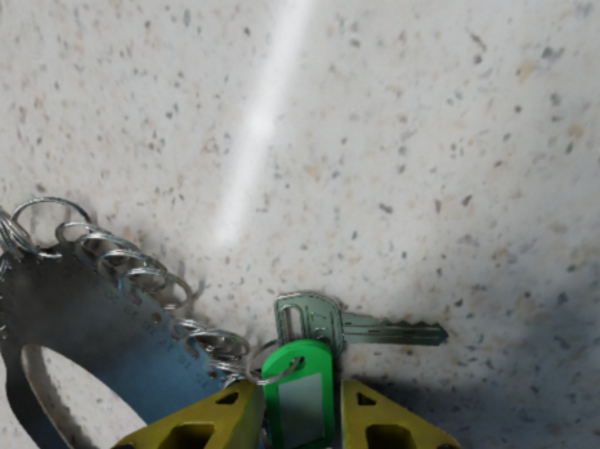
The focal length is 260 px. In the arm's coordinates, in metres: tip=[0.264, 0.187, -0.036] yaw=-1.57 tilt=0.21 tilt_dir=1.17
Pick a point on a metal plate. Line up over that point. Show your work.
Metal plate: at (80, 323)
Where the gripper would land: (306, 379)
Offset right in the image: about -0.089 m
Offset up in the image: about 0.014 m
Image right, in the arm's axes = (cos(yaw), sin(yaw)) = (cos(-1.57), sin(-1.57)) = (0.001, -1.000)
Image up, in the arm's axes = (-sin(yaw), cos(yaw)) = (1.000, 0.001)
Move = offset right * image right + offset up * image up = -0.089 * (0.001, -1.000) + 0.014 * (1.000, 0.001) = (0.014, 0.089) m
Target = tip + move = (0.264, 0.187) + (0.014, 0.089) = (0.278, 0.276) m
Distance to move = sqrt(0.014^2 + 0.089^2) = 0.090 m
Lined up to begin with (within 0.02 m)? 0.090 >= 0.02, so no
